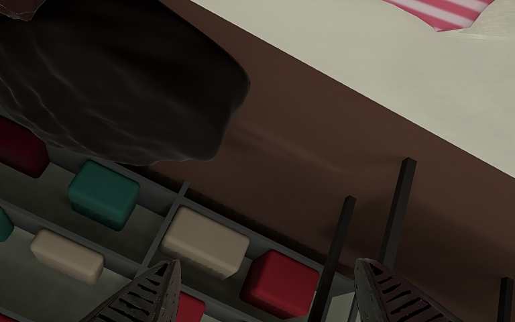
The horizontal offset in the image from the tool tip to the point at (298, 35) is 0.031 metres to the right.
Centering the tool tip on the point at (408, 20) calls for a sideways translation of 0.107 metres to the right.
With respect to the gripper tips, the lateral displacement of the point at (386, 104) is 0.114 metres to the right.
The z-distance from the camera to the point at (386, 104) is 0.402 metres.
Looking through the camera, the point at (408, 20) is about 0.322 metres away.
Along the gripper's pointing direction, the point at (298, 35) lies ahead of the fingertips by 0.272 metres.
